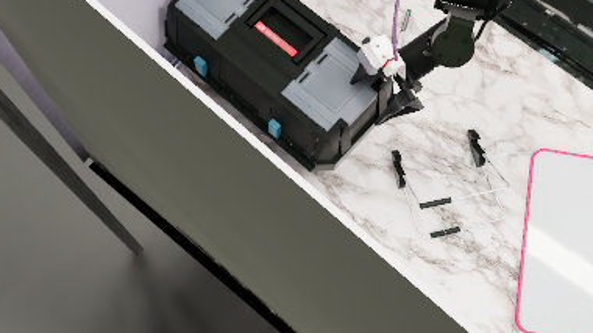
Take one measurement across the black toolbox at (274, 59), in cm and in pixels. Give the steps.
Actual size ≈ 22.5 cm
Endpoints: (234, 107), (315, 12)
Size in the image = √((315 − 234)² + (107 − 12)²) = 125 px
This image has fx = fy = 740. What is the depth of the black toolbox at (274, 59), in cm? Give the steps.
Depth = focal length × actual size / size in the image = 740 × 22.5 / 125 = 133.2 cm
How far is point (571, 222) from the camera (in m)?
1.345
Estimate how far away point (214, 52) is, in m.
1.301
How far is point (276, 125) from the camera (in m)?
1.298
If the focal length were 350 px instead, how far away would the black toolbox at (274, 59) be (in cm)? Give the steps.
Depth = focal length × actual size / size in the image = 350 × 22.5 / 125 = 63.0 cm
